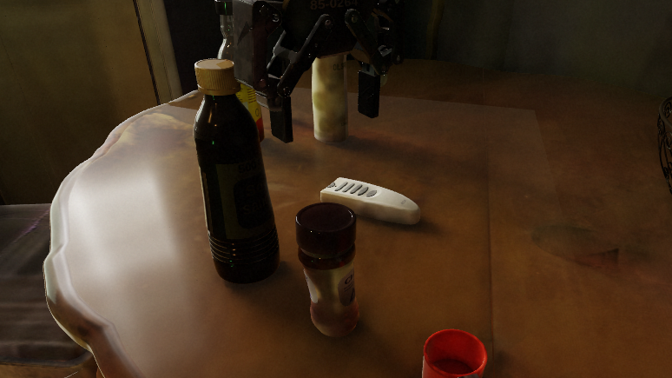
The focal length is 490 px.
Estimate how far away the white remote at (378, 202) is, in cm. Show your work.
Physical size ≈ 13.0 cm
Opposite edges: (324, 189), (420, 213)
Apparent size = sqrt((420 - 324)^2 + (213 - 189)^2) = 99 px
Depth = focal length * physical size / apparent size = 490 * 13.0 / 99 = 64.3 cm
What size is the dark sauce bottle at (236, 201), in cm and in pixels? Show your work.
Physical size ≈ 18.2 cm
Opposite edges: (218, 95), (251, 283)
Apparent size = sqrt((251 - 218)^2 + (283 - 95)^2) = 191 px
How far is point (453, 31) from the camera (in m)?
1.999
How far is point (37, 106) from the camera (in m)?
1.310
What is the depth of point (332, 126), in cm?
78.4
